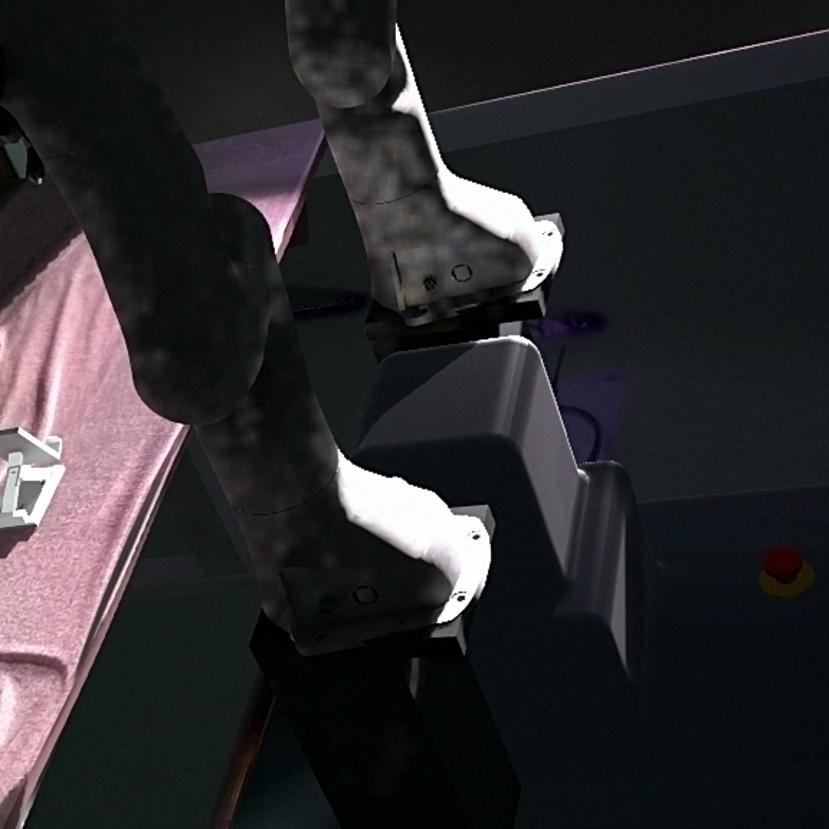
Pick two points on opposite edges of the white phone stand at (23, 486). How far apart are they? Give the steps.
Physical size ≈ 11.4 cm
Edges: (16, 427), (28, 527)
Size in the image = √((28 - 16)² + (527 - 427)²) = 101 px
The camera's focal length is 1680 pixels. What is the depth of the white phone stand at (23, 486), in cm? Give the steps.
Depth = focal length × physical size / size in the image = 1680 × 11.4 / 101 = 189.6 cm
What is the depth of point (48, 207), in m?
2.553
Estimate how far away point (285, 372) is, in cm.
145.7
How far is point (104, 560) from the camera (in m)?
1.796
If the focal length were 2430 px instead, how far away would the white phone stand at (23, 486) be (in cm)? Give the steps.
Depth = focal length × physical size / size in the image = 2430 × 11.4 / 101 = 274.3 cm
